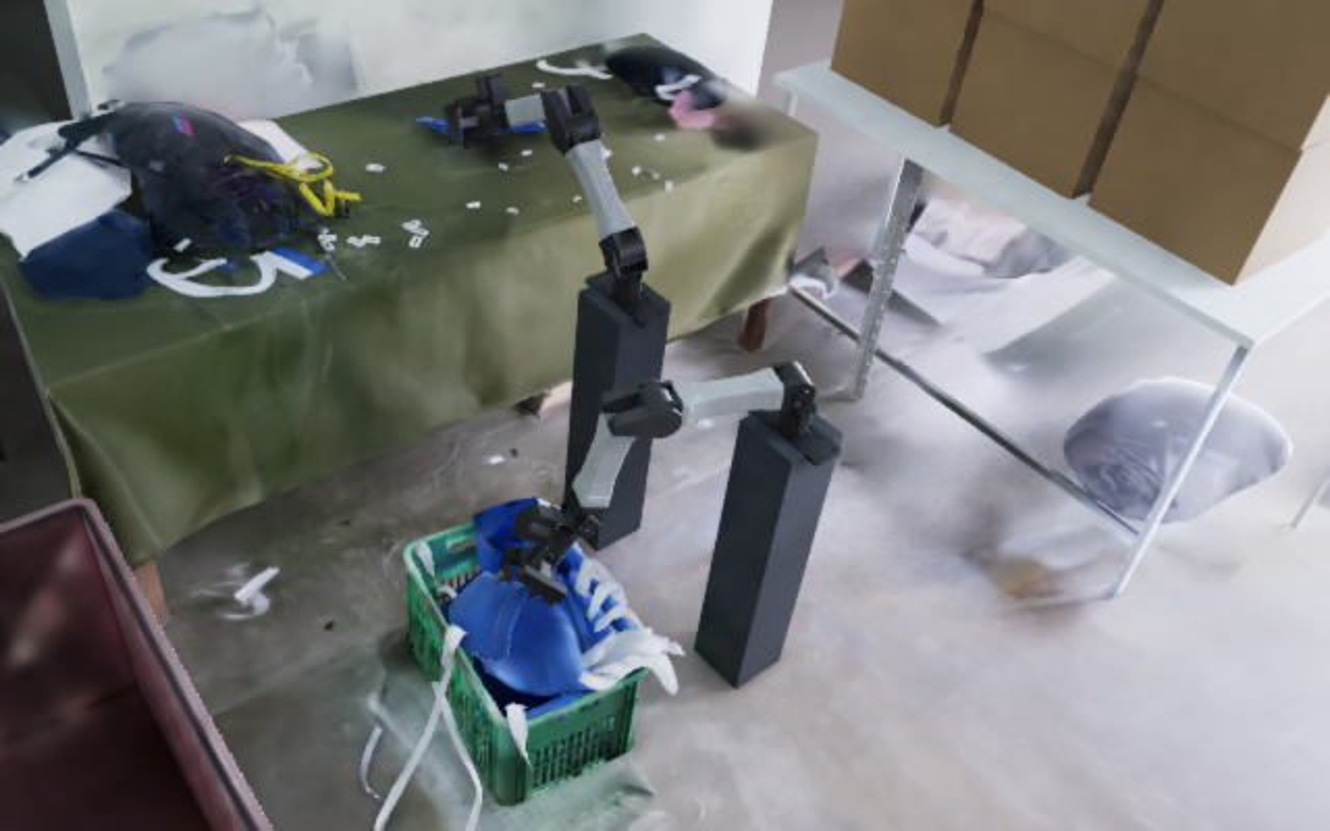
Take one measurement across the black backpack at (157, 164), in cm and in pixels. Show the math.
Physical span ≈ 50.2 cm
Edges: (71, 122), (294, 232)
Apparent span = √((294 - 71)² + (232 - 122)²) = 249 px
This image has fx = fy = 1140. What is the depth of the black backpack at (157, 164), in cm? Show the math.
Distance = focal length · physical span / apparent span = 1140 · 50.2 / 249 = 229.8 cm
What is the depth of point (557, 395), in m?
3.19
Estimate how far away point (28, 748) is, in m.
2.21
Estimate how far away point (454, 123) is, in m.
2.60
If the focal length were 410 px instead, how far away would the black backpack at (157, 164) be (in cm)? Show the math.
Distance = focal length · physical span / apparent span = 410 · 50.2 / 249 = 82.7 cm
